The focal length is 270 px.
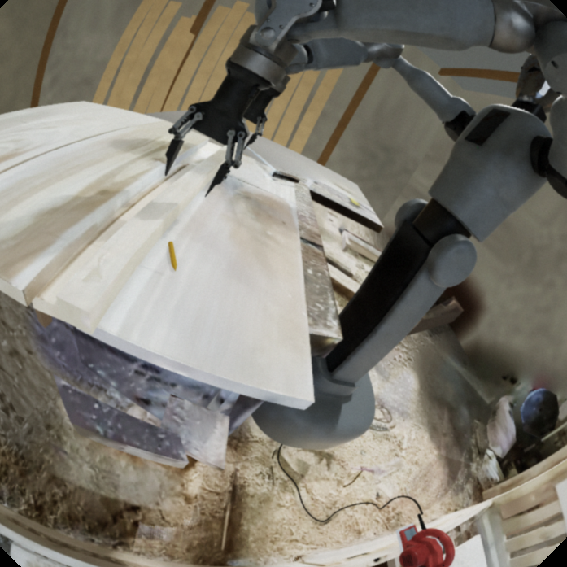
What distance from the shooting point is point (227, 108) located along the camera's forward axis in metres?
0.284

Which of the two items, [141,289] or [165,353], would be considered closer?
[165,353]

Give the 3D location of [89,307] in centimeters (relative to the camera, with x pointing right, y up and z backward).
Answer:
(-15.1, -2.0, -17.0)

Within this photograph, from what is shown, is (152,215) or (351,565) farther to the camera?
(351,565)

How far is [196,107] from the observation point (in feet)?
0.945

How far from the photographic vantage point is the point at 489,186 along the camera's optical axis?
466 mm

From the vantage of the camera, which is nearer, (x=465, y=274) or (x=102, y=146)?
(x=102, y=146)

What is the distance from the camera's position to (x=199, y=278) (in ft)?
0.986

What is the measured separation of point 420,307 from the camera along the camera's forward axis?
2.236 ft

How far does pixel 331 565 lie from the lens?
1.449 feet

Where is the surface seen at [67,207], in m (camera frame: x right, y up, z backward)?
(-0.265, 0.093, -0.244)

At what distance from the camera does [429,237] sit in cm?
60.5

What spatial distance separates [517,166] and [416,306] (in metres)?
0.459

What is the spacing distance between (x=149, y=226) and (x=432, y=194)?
0.662m

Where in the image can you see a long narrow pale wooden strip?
[126,245]

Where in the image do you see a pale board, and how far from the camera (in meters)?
(261, 329), 0.286 meters

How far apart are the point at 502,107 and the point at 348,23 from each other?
574 mm

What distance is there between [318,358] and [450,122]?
0.924m

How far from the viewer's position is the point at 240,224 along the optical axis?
1.453 feet
